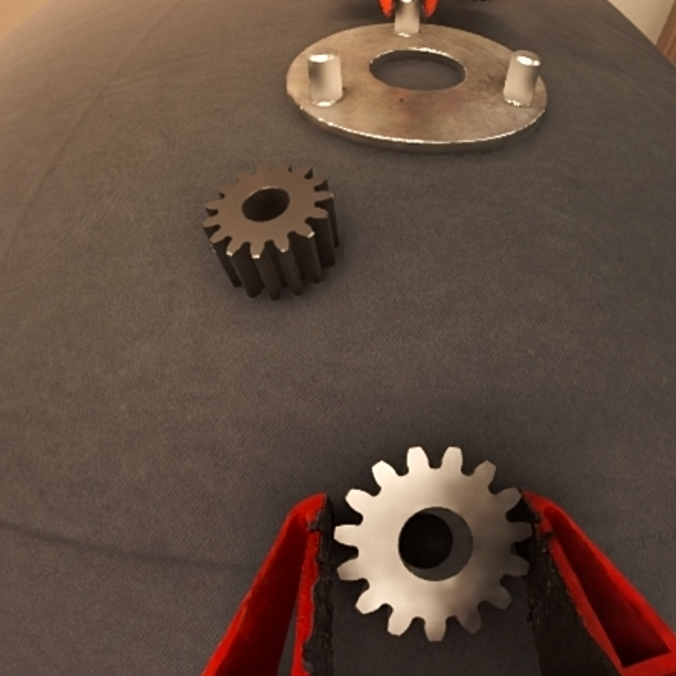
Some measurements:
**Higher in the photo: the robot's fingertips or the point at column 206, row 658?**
The robot's fingertips.

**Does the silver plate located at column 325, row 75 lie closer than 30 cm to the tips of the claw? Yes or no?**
Yes.

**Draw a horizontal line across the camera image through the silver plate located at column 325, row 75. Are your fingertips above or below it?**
Below.

